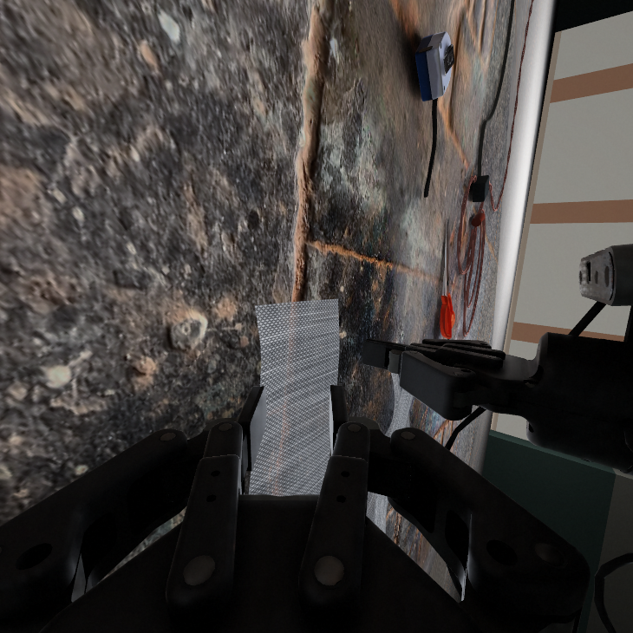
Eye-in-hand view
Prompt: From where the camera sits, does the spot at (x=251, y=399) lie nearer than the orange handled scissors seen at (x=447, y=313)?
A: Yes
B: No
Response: A

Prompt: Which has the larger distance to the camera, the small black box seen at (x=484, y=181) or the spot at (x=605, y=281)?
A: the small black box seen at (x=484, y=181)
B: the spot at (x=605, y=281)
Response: A

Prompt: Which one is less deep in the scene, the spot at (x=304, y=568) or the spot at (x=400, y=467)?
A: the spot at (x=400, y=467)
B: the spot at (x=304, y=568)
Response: B

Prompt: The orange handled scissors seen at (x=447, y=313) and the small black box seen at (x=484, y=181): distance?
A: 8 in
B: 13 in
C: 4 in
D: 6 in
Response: B

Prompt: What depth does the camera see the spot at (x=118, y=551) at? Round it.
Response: 4 in

